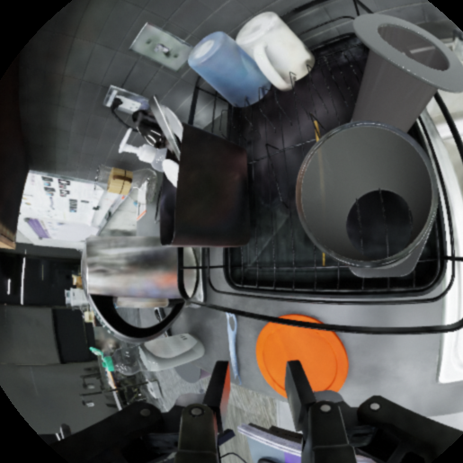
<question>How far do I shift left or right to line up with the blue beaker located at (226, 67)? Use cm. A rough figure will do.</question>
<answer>left: 4 cm</answer>
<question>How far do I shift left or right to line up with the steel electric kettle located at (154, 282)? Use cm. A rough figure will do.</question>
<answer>left: 18 cm</answer>
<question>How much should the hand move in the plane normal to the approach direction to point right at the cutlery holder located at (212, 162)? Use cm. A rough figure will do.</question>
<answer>left: 5 cm / up: 17 cm</answer>
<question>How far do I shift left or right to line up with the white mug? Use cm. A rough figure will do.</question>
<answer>right: 3 cm</answer>
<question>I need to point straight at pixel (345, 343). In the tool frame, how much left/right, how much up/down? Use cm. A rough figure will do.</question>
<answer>right: 12 cm / down: 6 cm</answer>
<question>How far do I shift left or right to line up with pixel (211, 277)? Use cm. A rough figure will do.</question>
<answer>left: 8 cm</answer>
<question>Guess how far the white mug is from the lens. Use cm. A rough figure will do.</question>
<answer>~20 cm</answer>
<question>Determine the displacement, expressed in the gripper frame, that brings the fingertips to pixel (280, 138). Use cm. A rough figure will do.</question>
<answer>right: 4 cm / up: 24 cm / forward: 19 cm</answer>
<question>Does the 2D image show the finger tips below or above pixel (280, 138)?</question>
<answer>below</answer>
